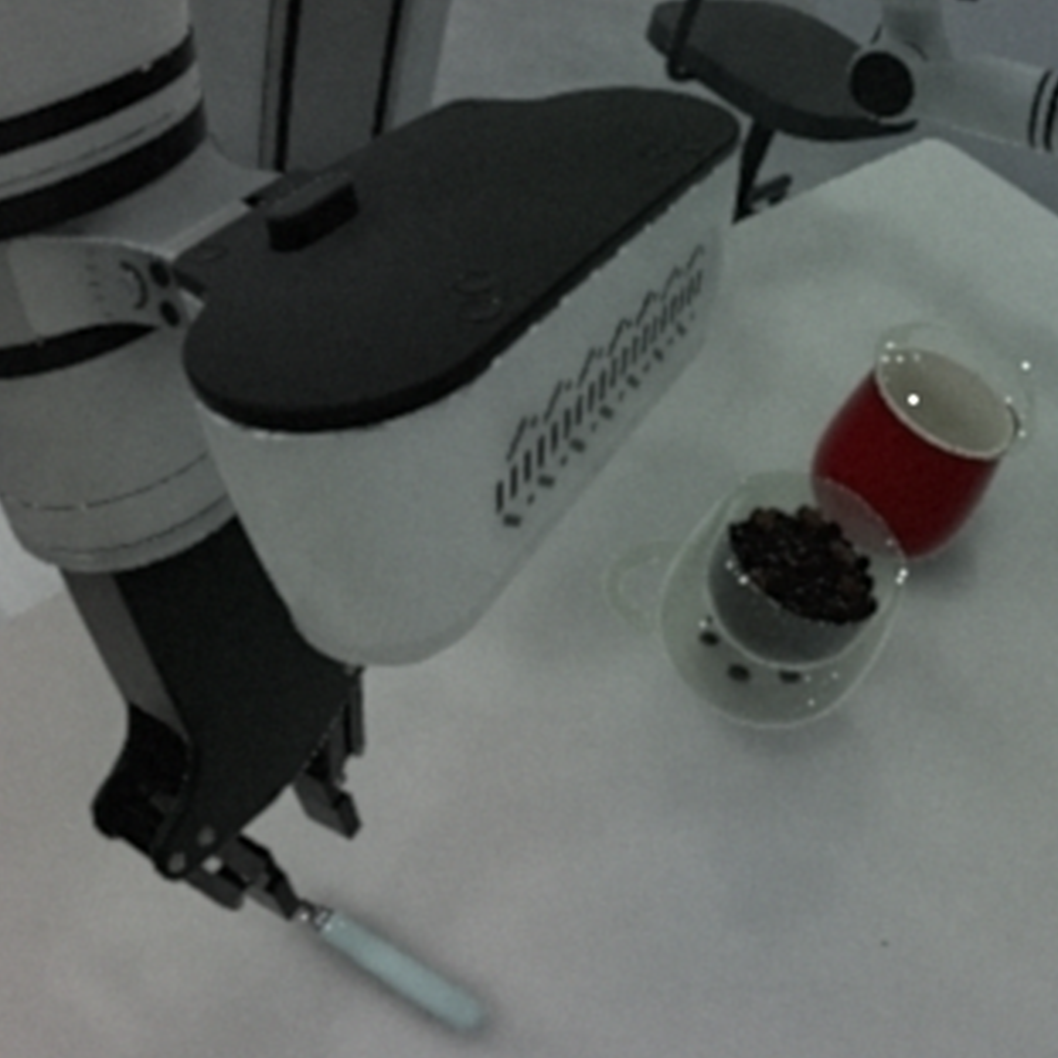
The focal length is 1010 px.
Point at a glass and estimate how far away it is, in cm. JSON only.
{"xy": [726, 614], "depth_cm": 38.8}
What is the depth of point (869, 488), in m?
0.487
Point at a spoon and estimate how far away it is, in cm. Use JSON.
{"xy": [382, 961], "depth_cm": 31.0}
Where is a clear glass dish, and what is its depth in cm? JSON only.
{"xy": [910, 365], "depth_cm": 46.0}
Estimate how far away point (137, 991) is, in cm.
28.5
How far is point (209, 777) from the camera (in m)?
0.208
